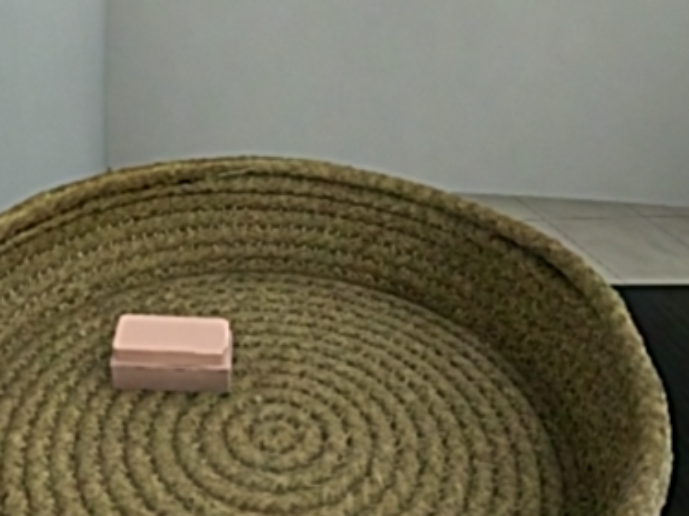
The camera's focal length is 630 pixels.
**Question:** Edge to edge, how wide is the pink toy brick?
**Answer:** 2.3 cm

**Question:** What length does the pink toy brick have?
**Answer:** 3.7 cm

